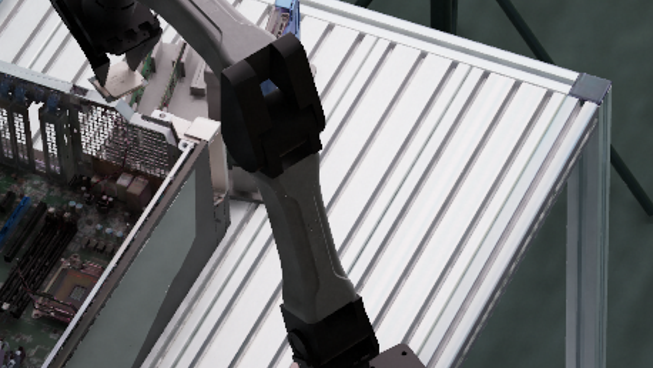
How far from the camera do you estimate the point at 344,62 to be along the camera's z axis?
473.9cm

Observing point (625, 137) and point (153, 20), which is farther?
point (625, 137)

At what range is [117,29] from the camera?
14.219ft

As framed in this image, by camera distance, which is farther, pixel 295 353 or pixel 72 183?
pixel 72 183

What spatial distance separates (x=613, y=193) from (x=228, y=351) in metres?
1.364

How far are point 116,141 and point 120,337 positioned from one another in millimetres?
280

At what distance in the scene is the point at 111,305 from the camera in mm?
4288

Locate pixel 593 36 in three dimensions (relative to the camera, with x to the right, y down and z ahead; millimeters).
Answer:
(391, -216, 5895)

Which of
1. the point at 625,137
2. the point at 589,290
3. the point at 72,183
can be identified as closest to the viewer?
the point at 72,183

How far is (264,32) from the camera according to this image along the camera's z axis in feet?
13.442

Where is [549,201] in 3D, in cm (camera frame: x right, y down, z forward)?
(25.5, 2.0, 459.8)

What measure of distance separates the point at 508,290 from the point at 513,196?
101.0 centimetres

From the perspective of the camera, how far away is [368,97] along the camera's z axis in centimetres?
468.5

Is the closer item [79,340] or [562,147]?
[79,340]

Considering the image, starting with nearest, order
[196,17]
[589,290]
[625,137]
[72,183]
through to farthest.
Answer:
1. [196,17]
2. [72,183]
3. [589,290]
4. [625,137]

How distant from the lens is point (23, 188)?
15.019 ft

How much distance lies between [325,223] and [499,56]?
0.601 meters

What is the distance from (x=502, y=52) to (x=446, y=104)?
106 millimetres

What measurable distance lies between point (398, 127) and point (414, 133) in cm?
2.2

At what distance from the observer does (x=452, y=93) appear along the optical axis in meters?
4.685

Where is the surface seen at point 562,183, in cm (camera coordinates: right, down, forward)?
(27.1, -0.1, 461.9)

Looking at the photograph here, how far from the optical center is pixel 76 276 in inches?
176.40

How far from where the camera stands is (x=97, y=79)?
173.63 inches
